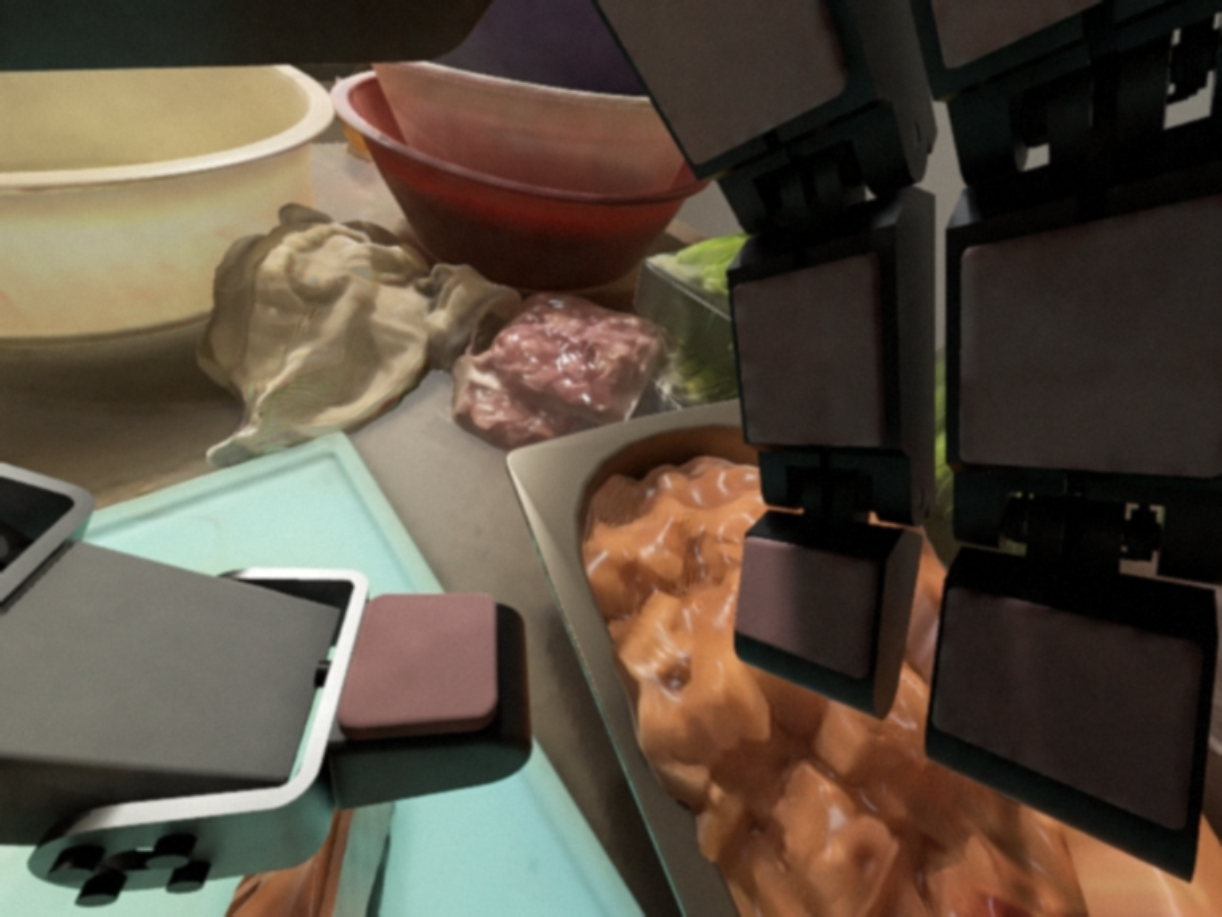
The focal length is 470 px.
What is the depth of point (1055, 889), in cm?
11.5
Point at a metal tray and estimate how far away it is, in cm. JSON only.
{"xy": [544, 489], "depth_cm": 20.5}
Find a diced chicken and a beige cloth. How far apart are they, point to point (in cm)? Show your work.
Diced chicken: at (797, 839), depth ≈ 12.5 cm
Beige cloth: at (322, 362), depth ≈ 27.1 cm
Offset in the image plane ≈ 26.9 cm
Depth offset = 27.1 − 12.5 = 14.6 cm
Total distance = √(offset in the image plane² + depth offset²) = √(26.9² + 14.6²) = 30.6 cm
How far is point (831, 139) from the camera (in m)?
0.070
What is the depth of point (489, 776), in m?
0.071
